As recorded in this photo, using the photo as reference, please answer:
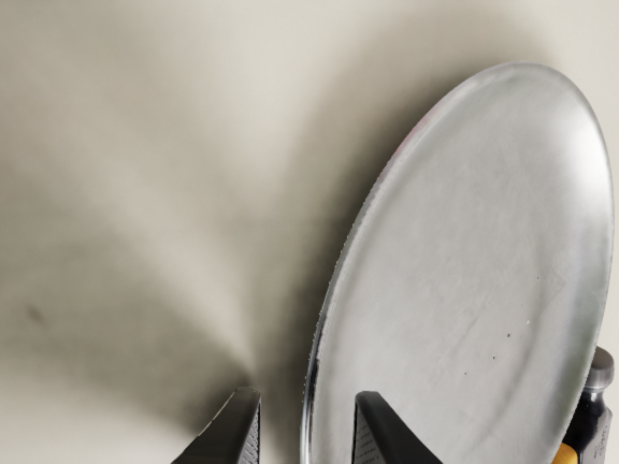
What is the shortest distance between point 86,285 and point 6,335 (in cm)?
1.6

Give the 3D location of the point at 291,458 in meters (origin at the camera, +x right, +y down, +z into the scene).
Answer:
(-0.006, 0.068, 0.129)

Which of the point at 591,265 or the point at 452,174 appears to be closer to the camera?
the point at 452,174

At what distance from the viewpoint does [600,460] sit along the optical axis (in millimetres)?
258

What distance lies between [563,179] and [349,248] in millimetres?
147

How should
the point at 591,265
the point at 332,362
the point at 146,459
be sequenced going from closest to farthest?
the point at 146,459 < the point at 332,362 < the point at 591,265

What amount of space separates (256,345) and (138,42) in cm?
7.7

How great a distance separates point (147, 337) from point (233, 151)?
47 mm

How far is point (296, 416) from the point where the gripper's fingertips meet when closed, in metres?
0.014

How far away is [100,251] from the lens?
8.4 cm

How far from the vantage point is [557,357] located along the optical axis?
0.760 feet

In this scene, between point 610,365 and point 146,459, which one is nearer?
point 146,459

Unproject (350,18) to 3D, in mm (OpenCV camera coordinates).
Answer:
(11, -57, 115)

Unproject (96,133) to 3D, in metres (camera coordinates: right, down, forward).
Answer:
(-0.041, -0.019, 0.080)

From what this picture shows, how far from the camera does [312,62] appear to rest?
4.31 inches

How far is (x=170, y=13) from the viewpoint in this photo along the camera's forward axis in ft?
0.280

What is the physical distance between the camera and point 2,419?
0.255 ft

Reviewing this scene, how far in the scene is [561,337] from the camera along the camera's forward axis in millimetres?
232

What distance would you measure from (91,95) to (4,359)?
0.171ft

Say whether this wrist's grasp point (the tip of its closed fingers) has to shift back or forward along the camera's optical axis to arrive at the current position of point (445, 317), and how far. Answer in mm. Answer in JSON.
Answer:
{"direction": "forward", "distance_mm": 54}

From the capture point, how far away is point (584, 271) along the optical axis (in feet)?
0.746

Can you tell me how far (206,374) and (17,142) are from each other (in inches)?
2.59

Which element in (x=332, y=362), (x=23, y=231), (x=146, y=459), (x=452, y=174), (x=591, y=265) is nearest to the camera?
(x=23, y=231)

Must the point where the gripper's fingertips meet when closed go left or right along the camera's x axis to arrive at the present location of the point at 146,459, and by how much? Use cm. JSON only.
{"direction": "left", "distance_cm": 3.7}

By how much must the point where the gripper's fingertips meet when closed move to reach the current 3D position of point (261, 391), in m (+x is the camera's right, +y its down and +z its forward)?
(-0.012, -0.006, 0.003)

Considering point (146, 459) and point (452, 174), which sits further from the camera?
point (452, 174)

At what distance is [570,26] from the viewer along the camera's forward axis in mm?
193
